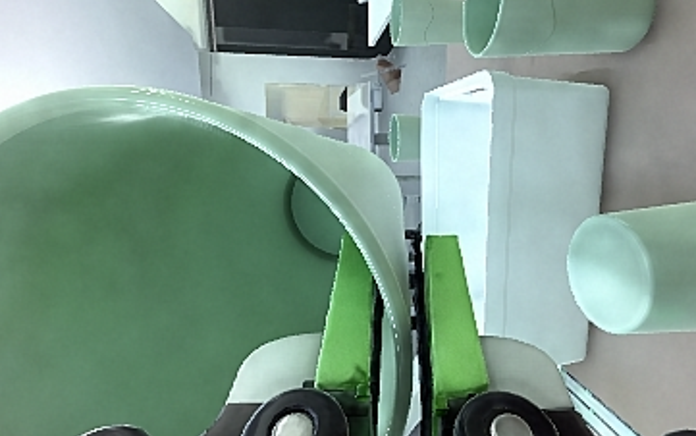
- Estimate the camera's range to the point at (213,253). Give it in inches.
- 6.4 in
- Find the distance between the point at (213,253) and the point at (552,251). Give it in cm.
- 37.7 cm
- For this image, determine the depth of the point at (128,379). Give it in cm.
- 11.3 cm
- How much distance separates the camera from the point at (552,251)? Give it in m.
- 0.415 m
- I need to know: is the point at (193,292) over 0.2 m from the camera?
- nope
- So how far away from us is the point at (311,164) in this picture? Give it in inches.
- 2.3 in
